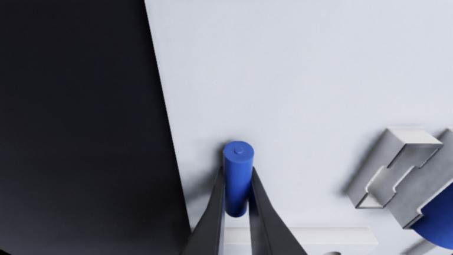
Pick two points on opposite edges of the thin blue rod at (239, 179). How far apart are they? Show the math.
Actual span ≈ 1.3 cm
Opposite edges: (224, 179), (250, 179)
Apparent span = 250 − 224 = 26 px
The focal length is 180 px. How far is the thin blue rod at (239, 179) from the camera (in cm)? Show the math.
Depth = focal length × actual span / apparent span = 180 × 1.3 / 26 = 9.0 cm
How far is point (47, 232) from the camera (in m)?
0.174
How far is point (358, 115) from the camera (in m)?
0.090
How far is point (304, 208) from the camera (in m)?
0.140
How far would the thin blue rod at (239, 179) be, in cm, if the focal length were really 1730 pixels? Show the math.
Depth = focal length × actual span / apparent span = 1730 × 1.3 / 26 = 86.5 cm
